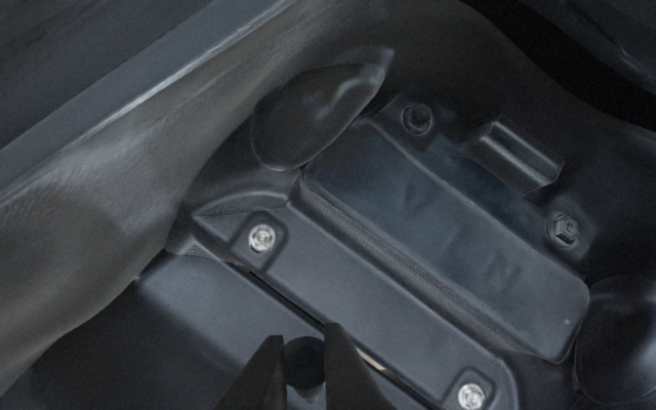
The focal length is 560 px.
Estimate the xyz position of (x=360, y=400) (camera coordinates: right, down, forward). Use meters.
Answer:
(0.004, 0.026, 0.076)

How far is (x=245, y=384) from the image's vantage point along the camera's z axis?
0.09m

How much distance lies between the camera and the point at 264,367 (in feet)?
0.31

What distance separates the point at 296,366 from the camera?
110mm

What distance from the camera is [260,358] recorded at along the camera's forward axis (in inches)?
3.88

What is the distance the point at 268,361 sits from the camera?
9.7cm

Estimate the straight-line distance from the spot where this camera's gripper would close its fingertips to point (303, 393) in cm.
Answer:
0.8

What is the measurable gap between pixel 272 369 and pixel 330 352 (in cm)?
1.0

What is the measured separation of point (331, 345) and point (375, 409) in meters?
0.02

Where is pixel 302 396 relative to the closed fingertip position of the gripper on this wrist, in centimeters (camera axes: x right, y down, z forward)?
(-0.1, 0.9, 0.2)

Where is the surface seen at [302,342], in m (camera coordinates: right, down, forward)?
(-0.005, 0.028, 0.114)

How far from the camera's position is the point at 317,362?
111mm

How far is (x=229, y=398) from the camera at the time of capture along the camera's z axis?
83 millimetres

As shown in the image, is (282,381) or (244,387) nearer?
(244,387)

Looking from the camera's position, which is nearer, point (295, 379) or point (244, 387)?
point (244, 387)

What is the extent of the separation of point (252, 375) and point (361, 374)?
19mm

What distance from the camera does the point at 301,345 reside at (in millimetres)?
113

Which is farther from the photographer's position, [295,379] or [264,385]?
[295,379]

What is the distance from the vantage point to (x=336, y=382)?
8.1cm

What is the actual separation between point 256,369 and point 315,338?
2.3 cm

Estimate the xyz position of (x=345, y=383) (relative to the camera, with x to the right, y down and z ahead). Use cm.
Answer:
(0.3, 2.6, 8.1)

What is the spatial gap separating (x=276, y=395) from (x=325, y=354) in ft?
0.04
